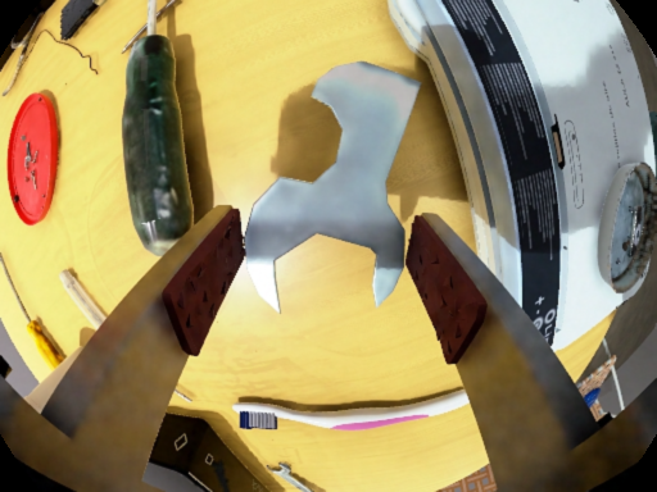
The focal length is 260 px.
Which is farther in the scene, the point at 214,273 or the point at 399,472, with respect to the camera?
the point at 399,472

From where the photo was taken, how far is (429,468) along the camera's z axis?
210 millimetres

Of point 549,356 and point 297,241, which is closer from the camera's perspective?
point 549,356

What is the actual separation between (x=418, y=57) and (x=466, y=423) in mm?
286

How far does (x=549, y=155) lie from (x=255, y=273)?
0.414 ft

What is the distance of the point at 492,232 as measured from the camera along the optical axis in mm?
104

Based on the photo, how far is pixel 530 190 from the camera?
82 millimetres

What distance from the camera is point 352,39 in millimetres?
100

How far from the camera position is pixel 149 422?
0.090 ft

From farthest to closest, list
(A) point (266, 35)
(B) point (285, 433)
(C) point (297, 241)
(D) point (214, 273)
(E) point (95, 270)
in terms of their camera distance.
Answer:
(B) point (285, 433)
(E) point (95, 270)
(A) point (266, 35)
(C) point (297, 241)
(D) point (214, 273)

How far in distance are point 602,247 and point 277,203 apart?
0.583ft

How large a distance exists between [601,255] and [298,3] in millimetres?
223

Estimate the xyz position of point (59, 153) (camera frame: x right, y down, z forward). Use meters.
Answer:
(-0.208, -0.072, 0.115)

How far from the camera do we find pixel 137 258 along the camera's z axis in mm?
137

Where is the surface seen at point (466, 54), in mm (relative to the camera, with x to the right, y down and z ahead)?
(51, -71, 68)

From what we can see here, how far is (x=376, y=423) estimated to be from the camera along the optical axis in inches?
6.04

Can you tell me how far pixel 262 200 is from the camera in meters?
0.073
